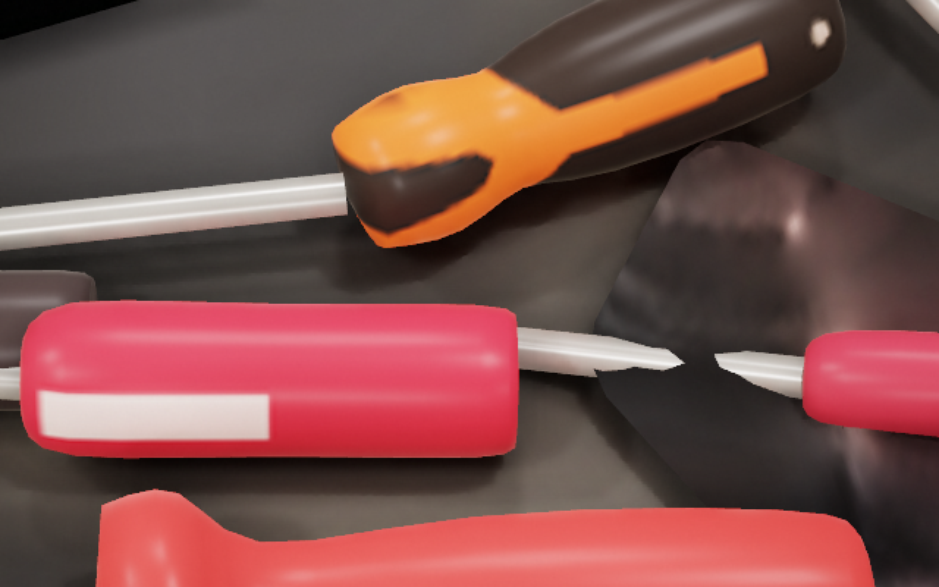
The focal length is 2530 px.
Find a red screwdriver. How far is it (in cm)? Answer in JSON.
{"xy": [873, 398], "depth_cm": 38.6}
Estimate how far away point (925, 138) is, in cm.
43.4
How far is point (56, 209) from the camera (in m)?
0.401
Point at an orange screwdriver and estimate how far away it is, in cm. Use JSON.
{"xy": [590, 103], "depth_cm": 40.5}
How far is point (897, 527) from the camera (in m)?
0.381
